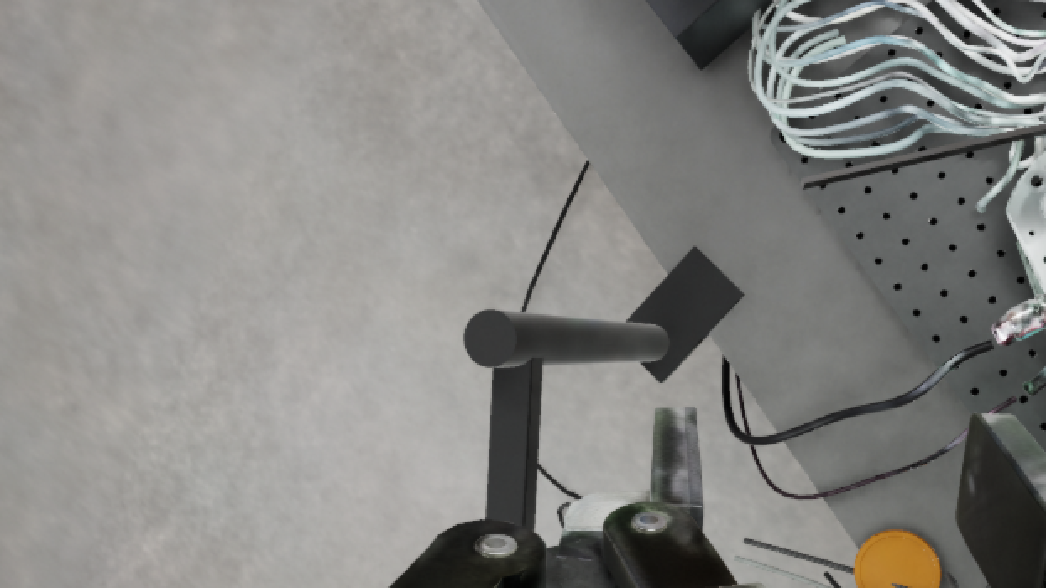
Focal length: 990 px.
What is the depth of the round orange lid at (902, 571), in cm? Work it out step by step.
Real size ~ 6.7 cm
Endpoints: (855, 571), (939, 571)
Apparent size = 939 - 855 = 84 px
Depth = focal length * real size / apparent size = 990 * 6.7 / 84 = 79.0 cm
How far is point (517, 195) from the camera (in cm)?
180.7
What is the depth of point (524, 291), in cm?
181.2
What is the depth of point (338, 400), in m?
1.940
